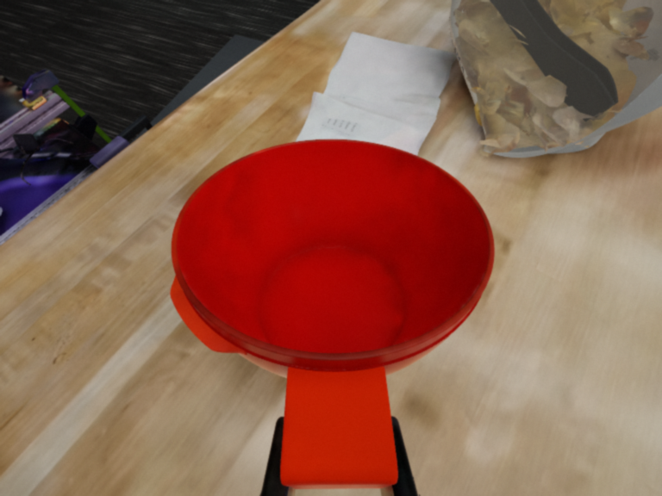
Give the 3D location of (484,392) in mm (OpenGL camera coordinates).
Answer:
(118, -111, -203)

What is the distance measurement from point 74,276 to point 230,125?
0.225m

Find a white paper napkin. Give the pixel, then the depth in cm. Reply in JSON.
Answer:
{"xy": [397, 75], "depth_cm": 35.3}

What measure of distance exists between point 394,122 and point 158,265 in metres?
0.293

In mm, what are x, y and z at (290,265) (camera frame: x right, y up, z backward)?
(-30, -13, -198)

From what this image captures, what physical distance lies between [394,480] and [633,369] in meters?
0.265

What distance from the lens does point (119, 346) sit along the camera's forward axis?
0.220 m

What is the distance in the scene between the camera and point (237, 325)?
0.131m

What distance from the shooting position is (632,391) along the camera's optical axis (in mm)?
202

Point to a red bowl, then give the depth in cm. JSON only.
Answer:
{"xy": [355, 229], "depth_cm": 19.9}

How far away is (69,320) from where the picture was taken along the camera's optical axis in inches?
9.03

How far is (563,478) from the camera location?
181 mm

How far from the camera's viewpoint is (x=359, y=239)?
0.202 m

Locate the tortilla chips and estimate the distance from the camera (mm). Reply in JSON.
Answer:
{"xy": [501, 140], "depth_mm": 278}

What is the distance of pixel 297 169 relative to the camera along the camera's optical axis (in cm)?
17.6

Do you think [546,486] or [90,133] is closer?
[546,486]

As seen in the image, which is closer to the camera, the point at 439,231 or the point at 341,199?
the point at 439,231

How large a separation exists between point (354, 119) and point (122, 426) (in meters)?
0.361

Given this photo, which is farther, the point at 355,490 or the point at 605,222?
the point at 605,222

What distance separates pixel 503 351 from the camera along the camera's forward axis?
0.215 m
